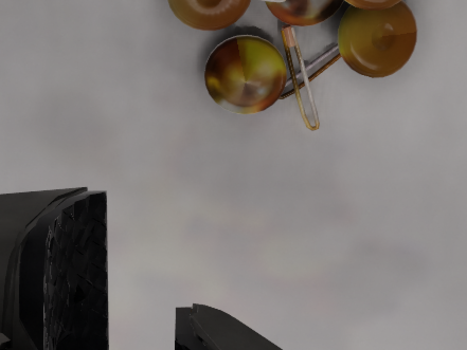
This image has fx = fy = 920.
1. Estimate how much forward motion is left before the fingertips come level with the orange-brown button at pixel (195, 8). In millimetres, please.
78 millimetres
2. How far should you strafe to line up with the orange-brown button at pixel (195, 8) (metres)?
right by 0.01 metres
